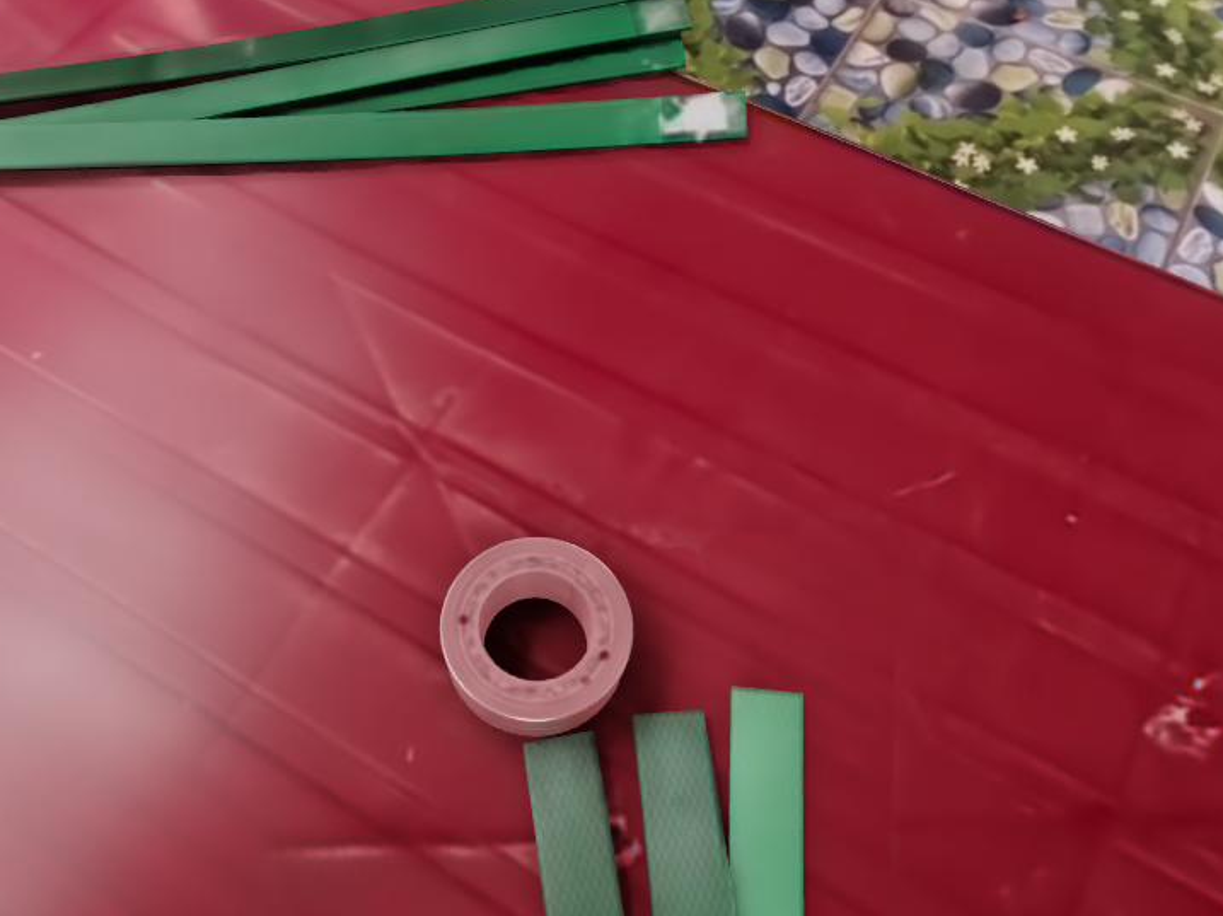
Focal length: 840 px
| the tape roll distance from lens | 184 millimetres |
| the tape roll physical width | 41 millimetres |
